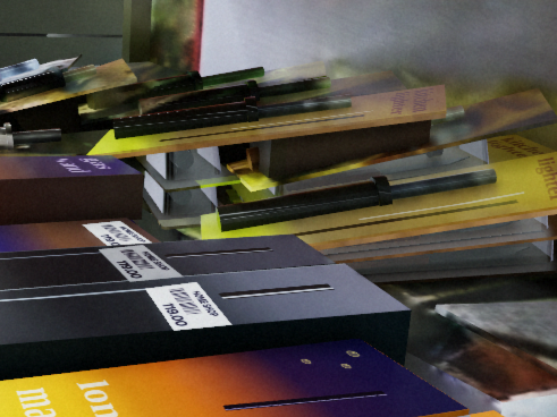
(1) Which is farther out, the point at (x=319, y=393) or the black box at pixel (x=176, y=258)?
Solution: The black box at pixel (x=176, y=258) is deeper.
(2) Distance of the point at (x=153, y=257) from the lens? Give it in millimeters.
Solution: 490 millimetres.
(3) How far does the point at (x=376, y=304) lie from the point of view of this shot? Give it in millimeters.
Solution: Roughly 454 millimetres.
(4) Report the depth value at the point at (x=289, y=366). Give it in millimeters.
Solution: Close to 406 millimetres.
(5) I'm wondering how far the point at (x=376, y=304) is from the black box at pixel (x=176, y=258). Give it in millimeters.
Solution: That's roughly 104 millimetres.
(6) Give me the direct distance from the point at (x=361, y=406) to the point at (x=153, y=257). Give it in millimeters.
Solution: roughly 155 millimetres
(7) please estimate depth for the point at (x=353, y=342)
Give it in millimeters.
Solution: Its depth is about 437 millimetres.
